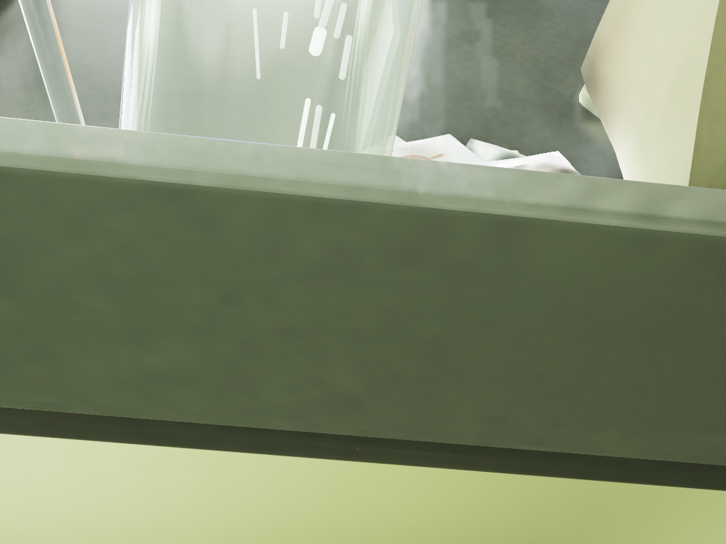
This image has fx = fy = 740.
- range to the point at <358, 233> (cm): 21
- the point at <496, 489> depth (cm): 31
- the point at <614, 242> range from camera (cm): 21
- depth of the point at <710, 447> (cm): 28
- measured depth of the point at <586, 42> (cm): 52
- the point at <320, 188> depth value (cm): 20
- dist the point at <358, 233> to the point at <614, 242> (cm): 7
- the point at <678, 226> distance from lens (cm): 21
